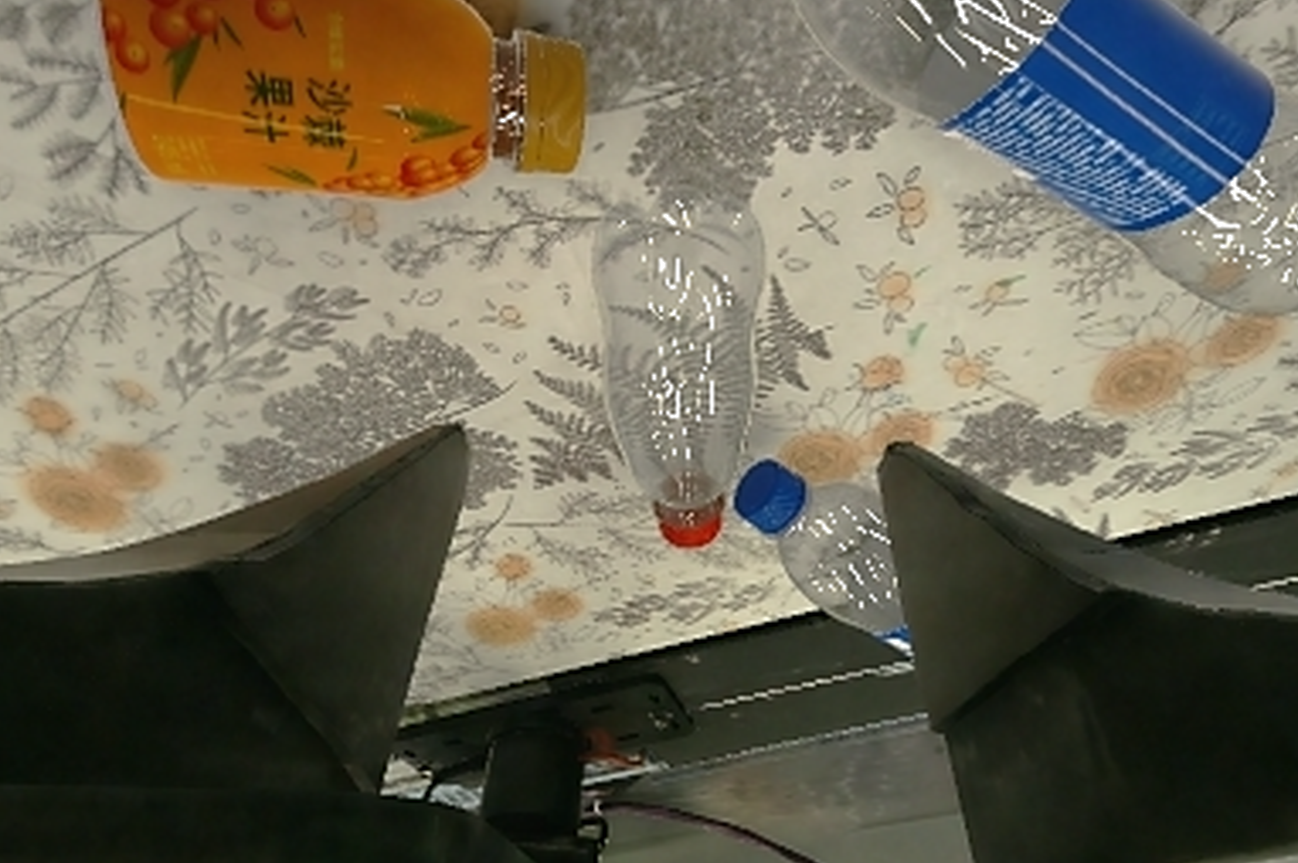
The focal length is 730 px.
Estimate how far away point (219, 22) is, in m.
0.175
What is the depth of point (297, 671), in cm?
8.8
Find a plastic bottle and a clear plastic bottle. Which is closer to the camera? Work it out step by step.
Plastic bottle: at (327, 113), depth ≈ 18.8 cm
Clear plastic bottle: at (677, 419), depth ≈ 25.8 cm
Compare the depths: 18.8 < 25.8
Closer: plastic bottle
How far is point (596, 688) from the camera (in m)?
0.464
